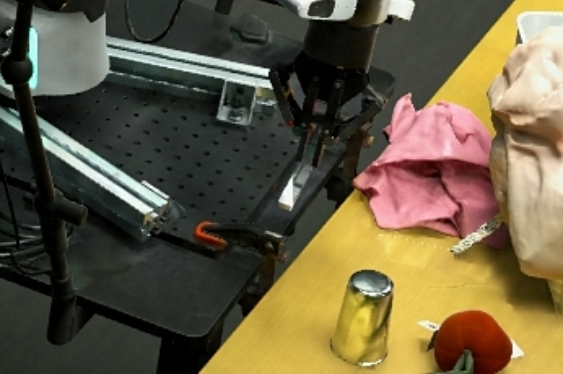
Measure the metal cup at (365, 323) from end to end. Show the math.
Real size ≈ 10.6 cm
Edge pixels: (353, 365), (381, 273)
Apparent size = √((381 − 353)² + (365 − 273)²) = 96 px
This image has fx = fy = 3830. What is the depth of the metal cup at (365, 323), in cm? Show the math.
Depth = focal length × real size / apparent size = 3830 × 10.6 / 96 = 422.9 cm
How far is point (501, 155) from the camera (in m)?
4.283
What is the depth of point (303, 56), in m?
4.165
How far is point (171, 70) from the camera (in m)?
4.504
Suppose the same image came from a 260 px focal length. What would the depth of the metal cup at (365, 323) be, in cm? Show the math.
Depth = focal length × real size / apparent size = 260 × 10.6 / 96 = 28.7 cm
